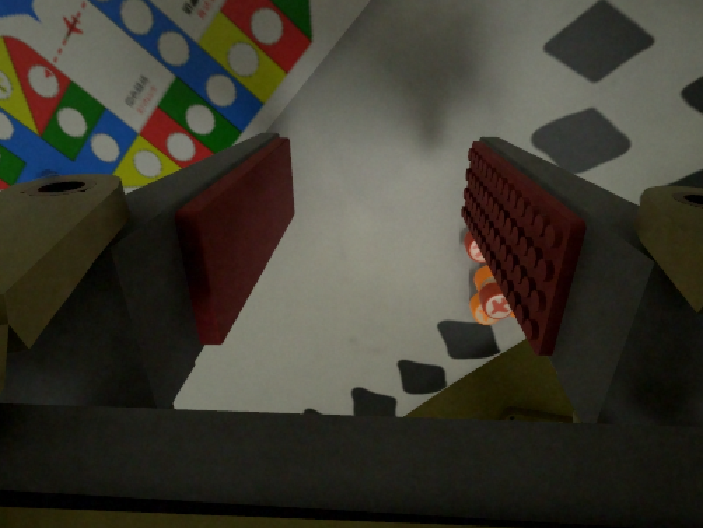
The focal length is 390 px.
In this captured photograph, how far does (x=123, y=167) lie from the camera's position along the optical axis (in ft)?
0.482

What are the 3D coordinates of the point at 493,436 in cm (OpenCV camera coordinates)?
(0.7, 0.9, 2.0)

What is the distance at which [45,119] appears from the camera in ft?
0.462

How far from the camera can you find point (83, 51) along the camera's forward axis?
129 mm

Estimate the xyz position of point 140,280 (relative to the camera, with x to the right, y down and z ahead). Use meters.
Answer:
(-0.023, 0.002, 0.044)

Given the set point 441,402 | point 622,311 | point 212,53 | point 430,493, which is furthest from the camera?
point 441,402

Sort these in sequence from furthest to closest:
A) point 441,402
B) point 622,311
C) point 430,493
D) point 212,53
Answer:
1. point 441,402
2. point 212,53
3. point 622,311
4. point 430,493

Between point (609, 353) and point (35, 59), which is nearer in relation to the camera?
point (609, 353)

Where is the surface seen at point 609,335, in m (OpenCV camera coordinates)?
(0.029, 0.008, 0.042)

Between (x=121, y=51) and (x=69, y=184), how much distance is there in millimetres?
116

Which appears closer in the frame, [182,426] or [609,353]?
[182,426]

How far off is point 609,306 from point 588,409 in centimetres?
1.4

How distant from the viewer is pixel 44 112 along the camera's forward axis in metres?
0.140

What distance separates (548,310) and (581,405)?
12 mm

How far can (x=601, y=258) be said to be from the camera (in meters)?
0.043

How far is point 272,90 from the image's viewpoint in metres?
0.130

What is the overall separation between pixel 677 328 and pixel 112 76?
0.538ft

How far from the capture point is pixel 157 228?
0.046 m

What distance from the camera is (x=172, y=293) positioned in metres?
0.051

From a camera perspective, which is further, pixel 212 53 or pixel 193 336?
pixel 212 53

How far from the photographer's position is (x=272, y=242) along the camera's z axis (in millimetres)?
86

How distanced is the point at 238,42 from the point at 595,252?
12.5 cm

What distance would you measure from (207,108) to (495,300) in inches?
4.91
